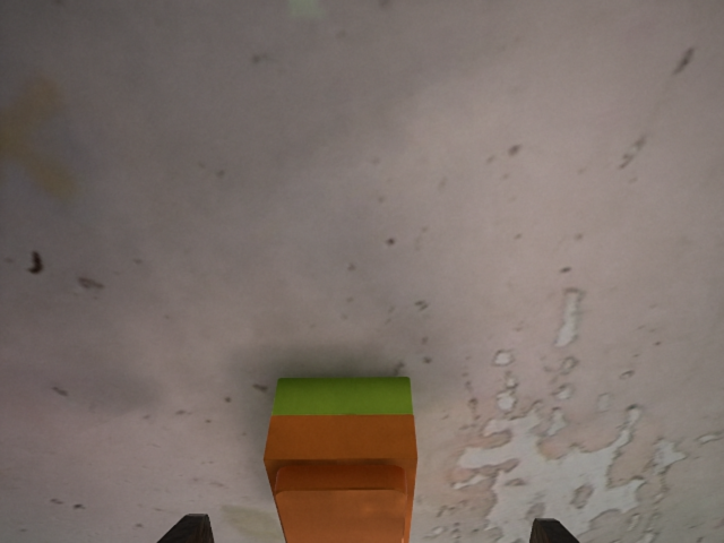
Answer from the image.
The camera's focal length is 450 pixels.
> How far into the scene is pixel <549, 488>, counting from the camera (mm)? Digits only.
135
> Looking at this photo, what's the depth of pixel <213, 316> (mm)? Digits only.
93
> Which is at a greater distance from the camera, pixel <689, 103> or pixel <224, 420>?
pixel <224, 420>
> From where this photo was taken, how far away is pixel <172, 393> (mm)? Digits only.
108
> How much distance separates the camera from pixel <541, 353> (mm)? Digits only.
100
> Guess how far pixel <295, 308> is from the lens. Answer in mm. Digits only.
92
